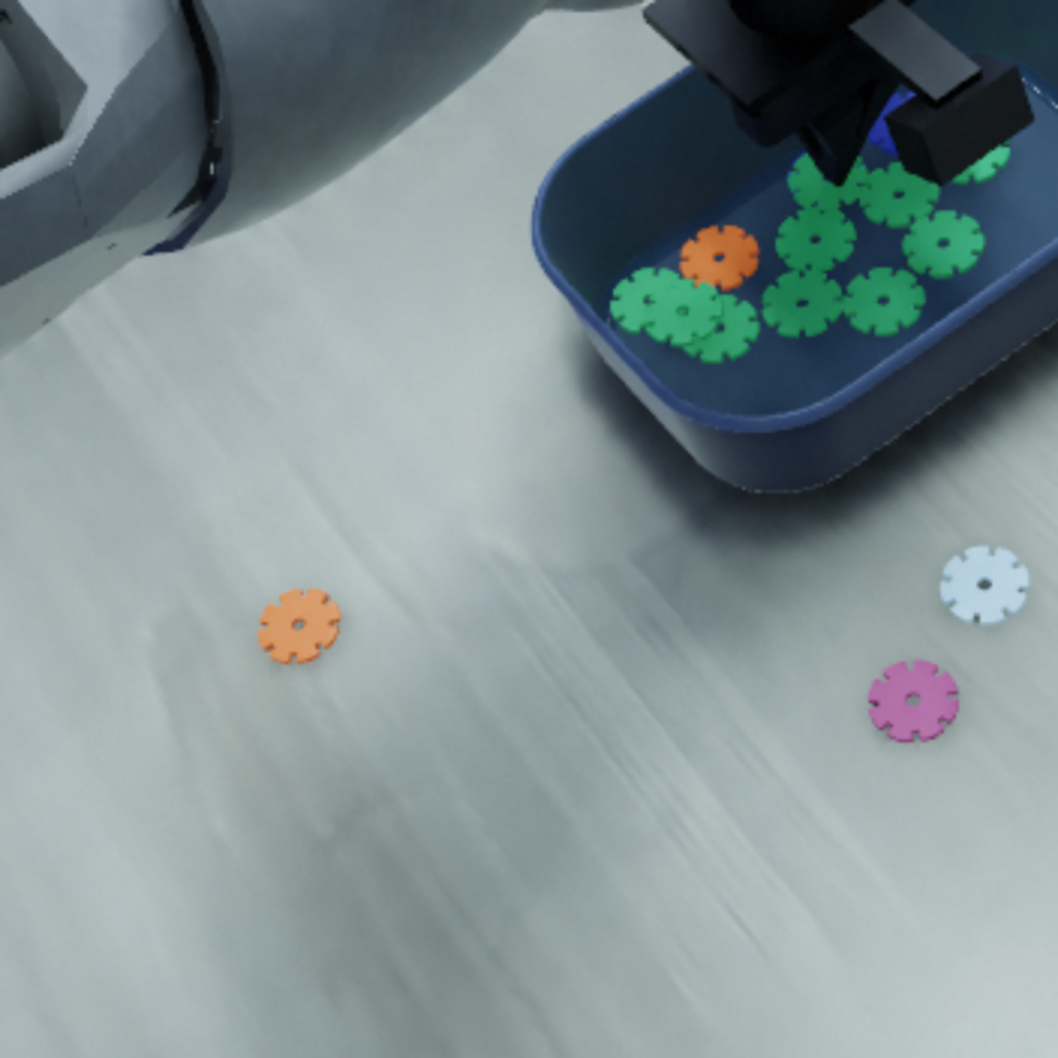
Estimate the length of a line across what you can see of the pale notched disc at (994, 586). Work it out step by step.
Actual size ≈ 3.3 cm
Edge pixels: (941, 586), (1030, 586)
Apparent size = 1030 − 941 = 89 px
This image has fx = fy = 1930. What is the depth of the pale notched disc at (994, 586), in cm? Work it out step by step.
Distance = focal length × actual size / apparent size = 1930 × 3.3 / 89 = 71.6 cm
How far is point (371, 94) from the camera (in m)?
0.405
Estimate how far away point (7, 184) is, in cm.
31.7
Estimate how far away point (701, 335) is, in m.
0.774
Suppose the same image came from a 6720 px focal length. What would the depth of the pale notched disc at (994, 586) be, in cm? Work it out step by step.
Distance = focal length × actual size / apparent size = 6720 × 3.3 / 89 = 249.2 cm
